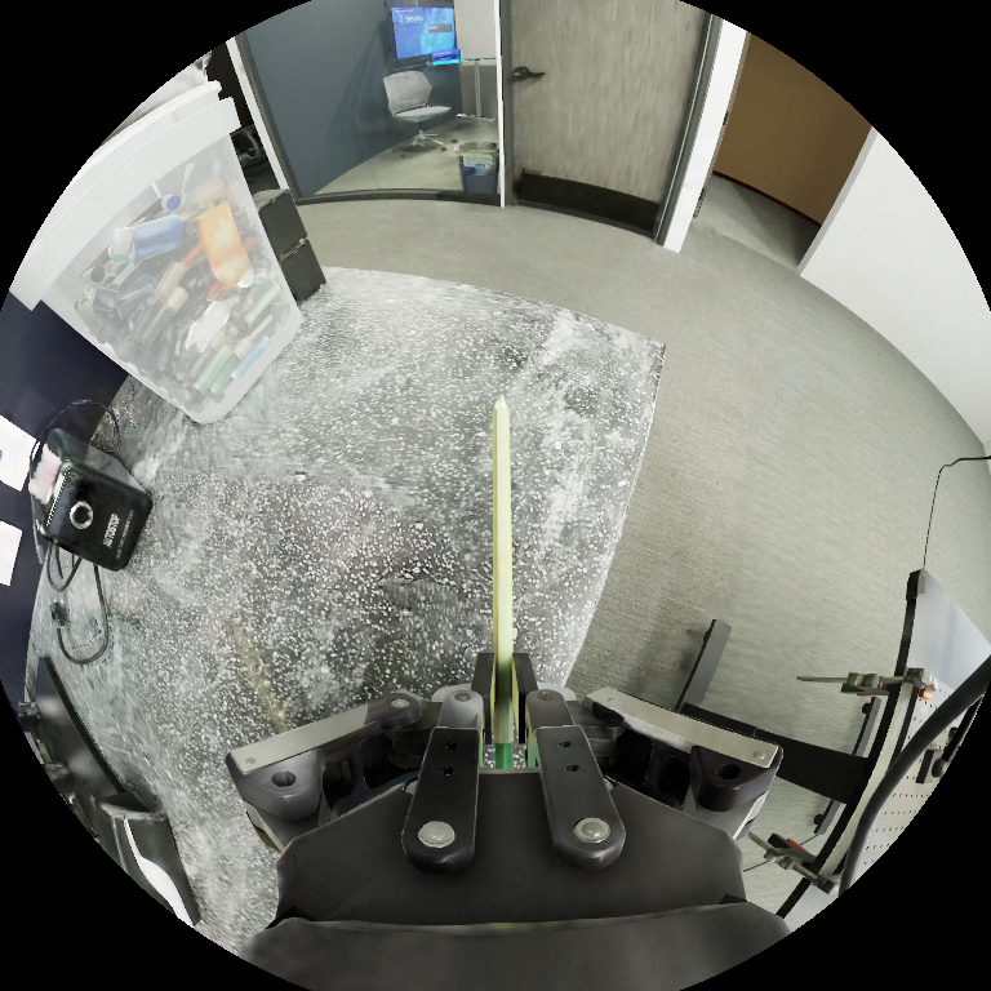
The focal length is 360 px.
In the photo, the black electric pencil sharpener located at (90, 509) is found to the left of the gripper.
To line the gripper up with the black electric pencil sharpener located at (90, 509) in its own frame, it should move 32.4 cm to the left and 6.5 cm up.
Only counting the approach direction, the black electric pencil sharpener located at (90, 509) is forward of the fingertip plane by 1.6 cm.
